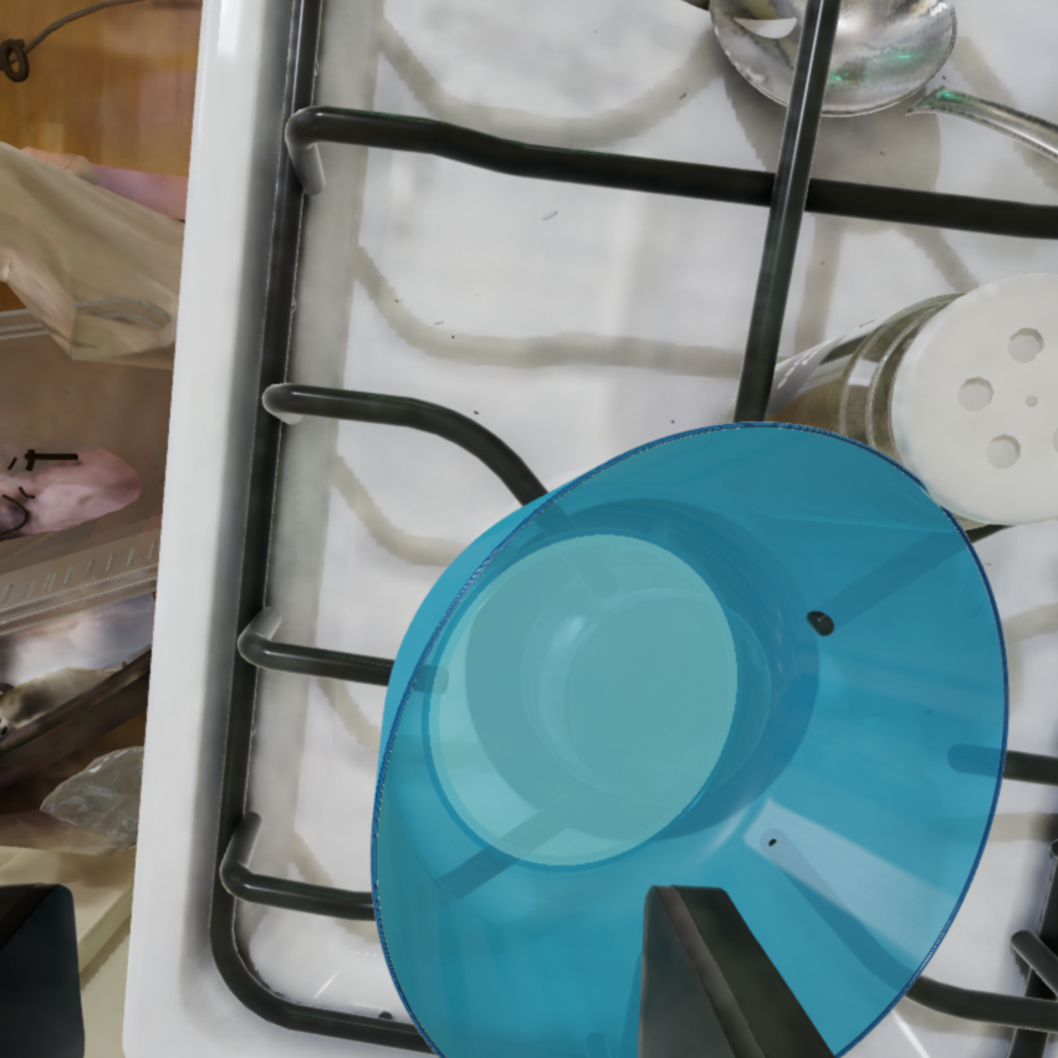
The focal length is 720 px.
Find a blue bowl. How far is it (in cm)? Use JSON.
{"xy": [698, 693], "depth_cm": 16.7}
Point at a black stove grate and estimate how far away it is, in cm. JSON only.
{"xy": [755, 387], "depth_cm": 15.2}
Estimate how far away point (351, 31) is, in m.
0.189
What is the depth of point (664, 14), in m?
0.190
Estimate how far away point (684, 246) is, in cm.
19.9
